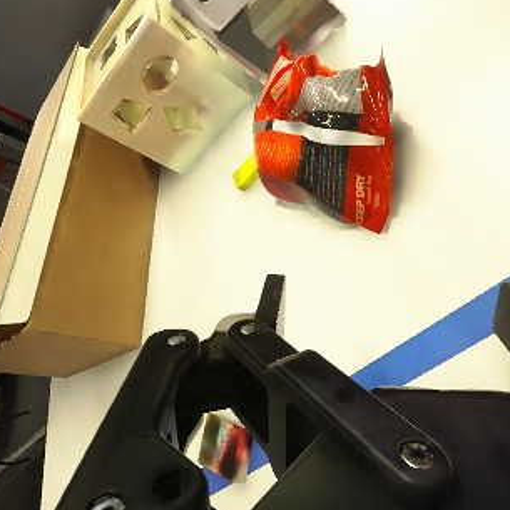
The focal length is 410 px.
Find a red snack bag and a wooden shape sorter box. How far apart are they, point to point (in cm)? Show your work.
Red snack bag: at (298, 121), depth ~ 30.5 cm
Wooden shape sorter box: at (209, 79), depth ~ 45.8 cm
Offset across the image ~ 13.7 cm
Depth offset = 45.8 - 30.5 = 15.3 cm
Straight-line distance = sqrt(offset across the image**2 + depth offset**2) = sqrt(13.7**2 + 15.3**2) = 20.5 cm
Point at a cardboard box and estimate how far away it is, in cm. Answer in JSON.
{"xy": [56, 248], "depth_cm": 43.7}
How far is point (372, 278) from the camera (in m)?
0.298
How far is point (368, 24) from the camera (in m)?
0.396
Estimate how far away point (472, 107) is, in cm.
29.0
